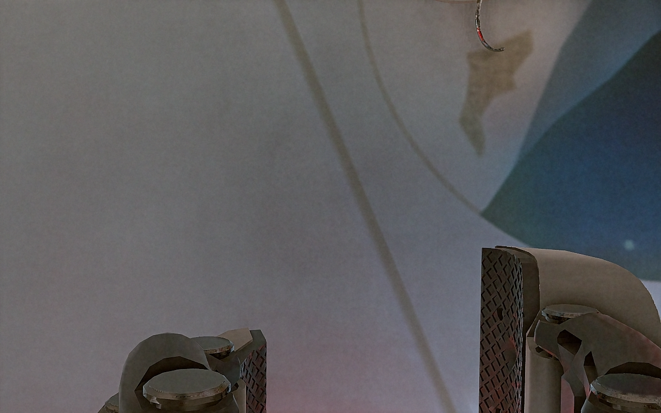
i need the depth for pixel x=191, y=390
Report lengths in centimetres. Approximately 6.2 cm.
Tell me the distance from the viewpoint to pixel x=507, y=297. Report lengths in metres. Approximately 0.121 m.
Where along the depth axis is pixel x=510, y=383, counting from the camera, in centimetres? Approximately 12.0 cm.
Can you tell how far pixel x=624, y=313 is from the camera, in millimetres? Approximately 104 mm.
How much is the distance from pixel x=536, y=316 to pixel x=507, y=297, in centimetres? Approximately 1.4 cm.
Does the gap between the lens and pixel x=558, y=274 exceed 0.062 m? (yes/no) Yes.
